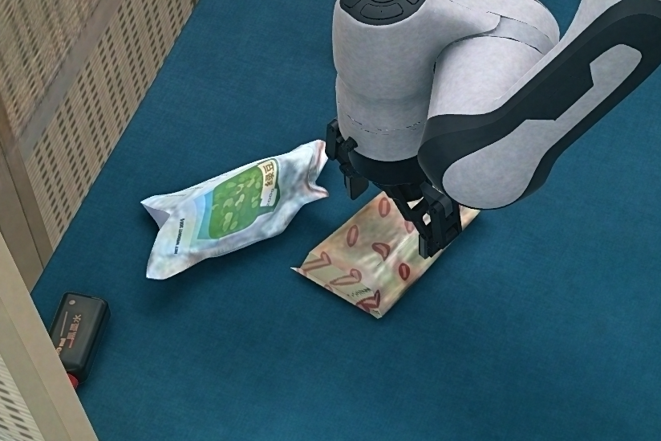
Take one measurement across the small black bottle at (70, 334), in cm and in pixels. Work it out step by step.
Physical size ≈ 4.8 cm
Endpoints: (50, 327), (100, 345)
Size in the image = √((100 − 50)² + (345 − 327)²) = 53 px
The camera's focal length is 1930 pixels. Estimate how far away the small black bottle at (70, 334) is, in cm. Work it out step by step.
Distance = focal length × physical size / size in the image = 1930 × 4.8 / 53 = 174.8 cm
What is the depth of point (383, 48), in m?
1.480
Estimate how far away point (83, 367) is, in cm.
172.7
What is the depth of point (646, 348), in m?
1.745
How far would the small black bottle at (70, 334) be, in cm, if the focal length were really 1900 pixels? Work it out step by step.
Distance = focal length × physical size / size in the image = 1900 × 4.8 / 53 = 172.1 cm
